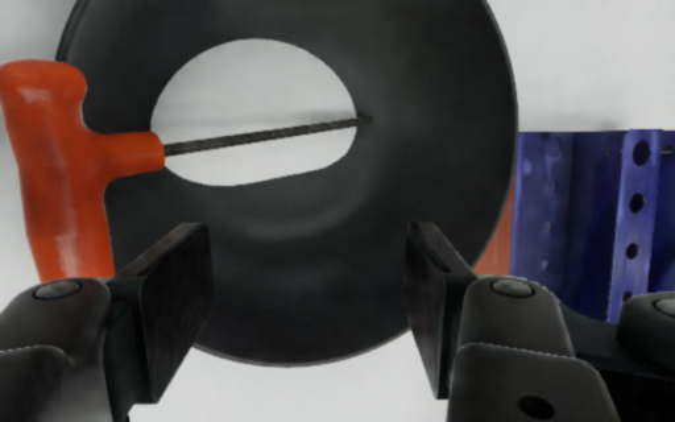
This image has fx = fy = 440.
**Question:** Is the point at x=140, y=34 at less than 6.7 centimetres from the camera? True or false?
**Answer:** false

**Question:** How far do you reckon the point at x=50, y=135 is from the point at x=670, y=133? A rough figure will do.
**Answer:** 28 centimetres

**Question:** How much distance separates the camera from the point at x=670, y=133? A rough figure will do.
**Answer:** 23 centimetres

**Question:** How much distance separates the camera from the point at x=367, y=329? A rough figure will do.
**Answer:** 19 centimetres

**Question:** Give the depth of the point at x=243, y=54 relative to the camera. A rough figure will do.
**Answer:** 20 centimetres

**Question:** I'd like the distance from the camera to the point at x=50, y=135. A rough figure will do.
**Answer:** 11 centimetres

